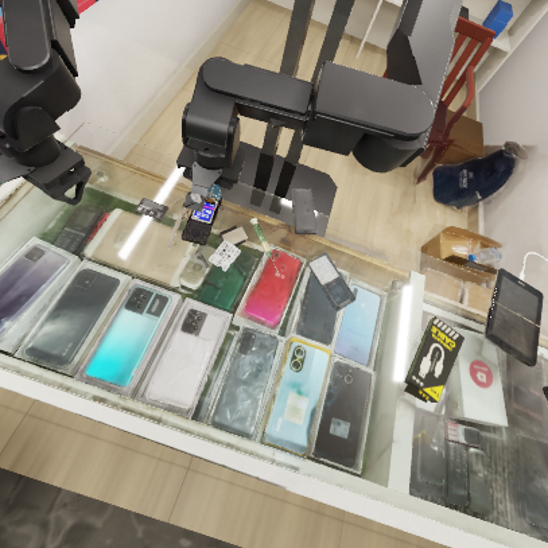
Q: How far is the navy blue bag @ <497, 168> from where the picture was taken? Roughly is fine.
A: Approximately 6 ft.
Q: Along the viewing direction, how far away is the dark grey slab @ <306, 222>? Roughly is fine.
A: Approximately 2 ft.
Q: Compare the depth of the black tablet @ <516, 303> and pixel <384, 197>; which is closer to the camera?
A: The black tablet @ <516, 303>.
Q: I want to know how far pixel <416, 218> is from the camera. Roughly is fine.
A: Approximately 6 ft.
